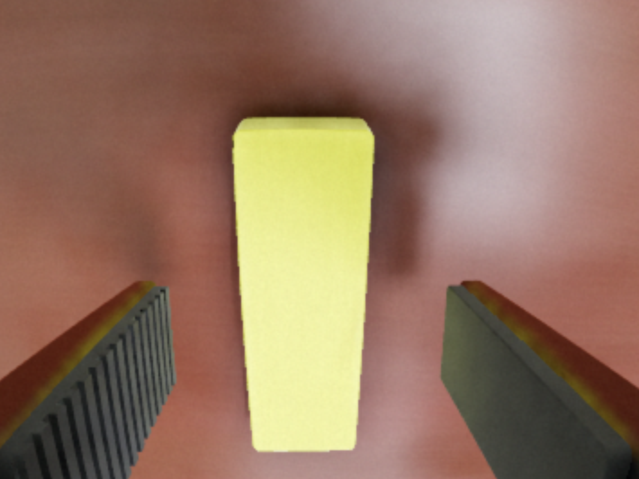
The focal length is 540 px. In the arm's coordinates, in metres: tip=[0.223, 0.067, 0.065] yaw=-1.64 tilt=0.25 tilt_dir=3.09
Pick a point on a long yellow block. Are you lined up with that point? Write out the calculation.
Long yellow block: pixel (276, 179)
Spot straight below the gripper: (307, 293)
Gap right in the image ≈ -0.006 m
Gap up in the image ≈ 0.027 m
Image right, in the arm's axes = (cos(yaw), sin(yaw)) = (cos(-1.64), sin(-1.64)) = (-0.069, -0.998)
Image up, in the arm's axes = (-sin(yaw), cos(yaw)) = (0.998, -0.069)
Move = gap right × image right + gap up × image up = -0.006 × (-0.069, -0.998) + 0.027 × (0.998, -0.069) = (0.027, 0.004) m
New position = tip + move = (0.223, 0.067) + (0.027, 0.004) = (0.250, 0.071) m
Length of the move = √(0.027² + 0.004²) = 0.027 m
Lined up (within 0.02 m)? 0.027 ≥ 0.02, so no
